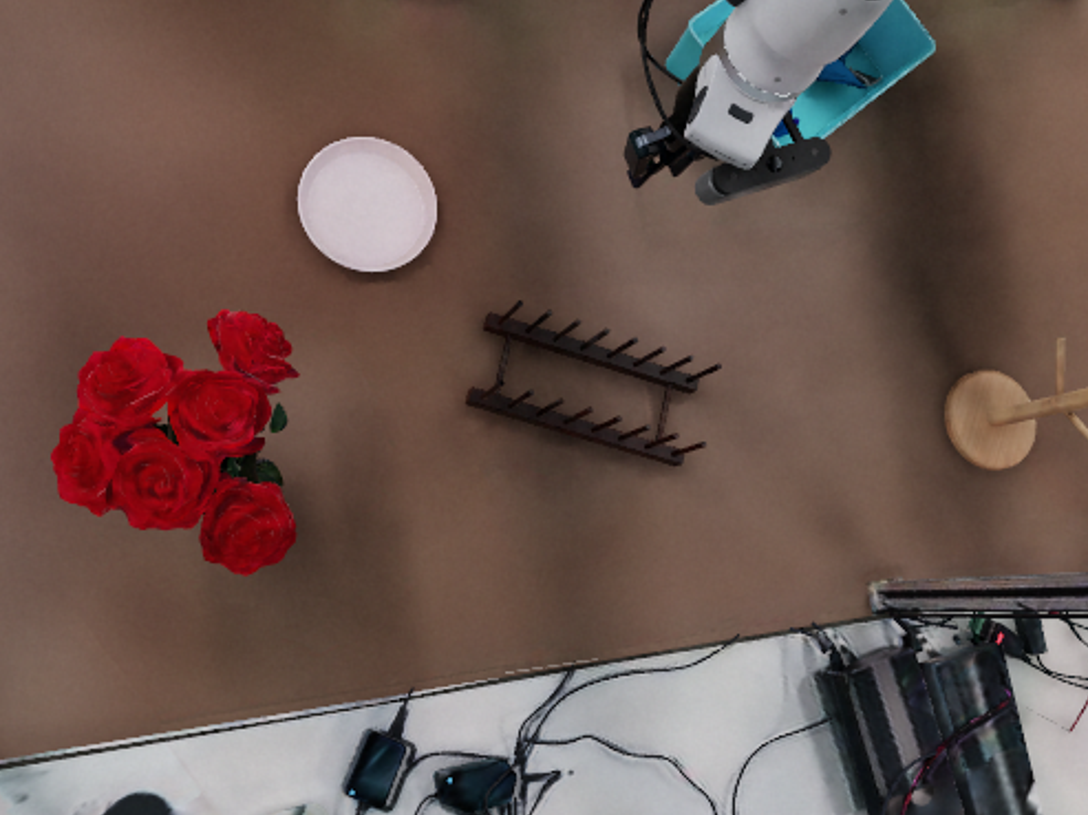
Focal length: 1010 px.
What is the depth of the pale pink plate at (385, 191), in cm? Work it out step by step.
True size ≈ 18.2 cm
Edge pixels: (298, 204), (436, 204)
Apparent size = 436 - 298 = 138 px
Distance from the camera = focal length · true size / apparent size = 1010 · 18.2 / 138 = 133.2 cm
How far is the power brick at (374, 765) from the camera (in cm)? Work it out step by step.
True size ≈ 8.1 cm
Edge pixels: (361, 801), (387, 735)
Apparent size = √((387 - 361)² + (801 - 735)²) = 71 px
Distance from the camera = focal length · true size / apparent size = 1010 · 8.1 / 71 = 115.2 cm
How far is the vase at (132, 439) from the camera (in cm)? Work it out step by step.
True size ≈ 18.5 cm
Edge pixels: (60, 438), (264, 443)
Apparent size = √((264 - 60)² + (443 - 438)²) = 204 px
Distance from the camera = focal length · true size / apparent size = 1010 · 18.5 / 204 = 91.6 cm
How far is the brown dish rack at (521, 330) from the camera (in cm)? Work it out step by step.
True size ≈ 12.6 cm
Edge pixels: (579, 437), (605, 349)
Apparent size = √((605 - 579)² + (437 - 349)²) = 92 px
Distance from the camera = focal length · true size / apparent size = 1010 · 12.6 / 92 = 138.3 cm
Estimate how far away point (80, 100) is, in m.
1.27
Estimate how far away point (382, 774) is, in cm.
119.8
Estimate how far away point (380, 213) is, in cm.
133.1
